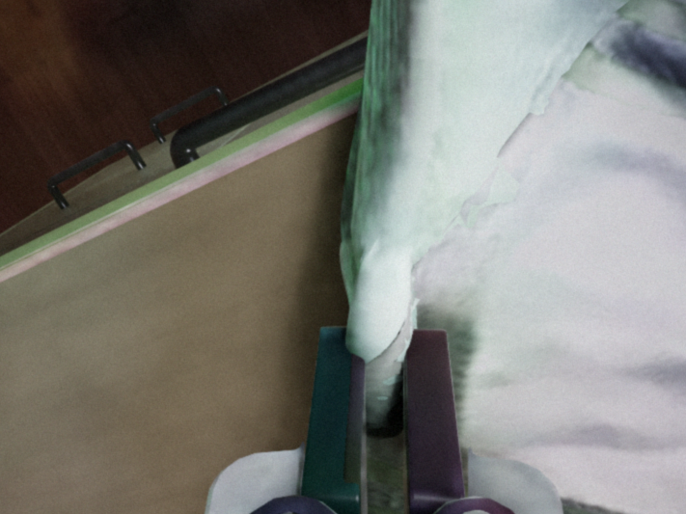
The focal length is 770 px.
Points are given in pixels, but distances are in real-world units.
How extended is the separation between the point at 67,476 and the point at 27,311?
0.158 feet

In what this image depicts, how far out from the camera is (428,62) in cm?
11.7

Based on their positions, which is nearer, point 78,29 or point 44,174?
point 78,29

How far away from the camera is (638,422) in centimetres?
14.2

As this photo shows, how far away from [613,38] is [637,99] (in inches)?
0.39

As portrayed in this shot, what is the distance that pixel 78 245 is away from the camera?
167 mm

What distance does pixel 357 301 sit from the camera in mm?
117

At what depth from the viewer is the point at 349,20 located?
1051 millimetres

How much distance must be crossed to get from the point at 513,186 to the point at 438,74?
21 millimetres

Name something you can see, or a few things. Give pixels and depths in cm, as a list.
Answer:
- dark grey bar handle (234, 120): 26.3 cm

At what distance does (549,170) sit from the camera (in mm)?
119

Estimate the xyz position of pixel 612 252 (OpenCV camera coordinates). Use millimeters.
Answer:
(44, -1, 125)

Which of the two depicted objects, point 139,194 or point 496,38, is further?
point 139,194

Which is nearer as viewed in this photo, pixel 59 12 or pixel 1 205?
pixel 59 12

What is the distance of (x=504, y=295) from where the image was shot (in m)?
0.13

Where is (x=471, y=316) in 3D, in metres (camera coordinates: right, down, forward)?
(0.022, 0.010, 0.129)

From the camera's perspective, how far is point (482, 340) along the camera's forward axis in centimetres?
13.2

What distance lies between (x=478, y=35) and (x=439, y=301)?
42 mm
